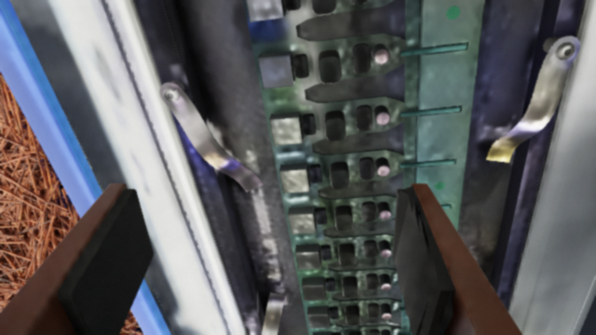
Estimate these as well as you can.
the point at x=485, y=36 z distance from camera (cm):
16.3
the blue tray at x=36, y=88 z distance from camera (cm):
14.4
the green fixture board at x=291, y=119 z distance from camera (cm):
17.6
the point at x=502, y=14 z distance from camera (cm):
15.8
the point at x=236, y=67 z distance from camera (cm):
17.3
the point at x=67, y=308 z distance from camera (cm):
7.7
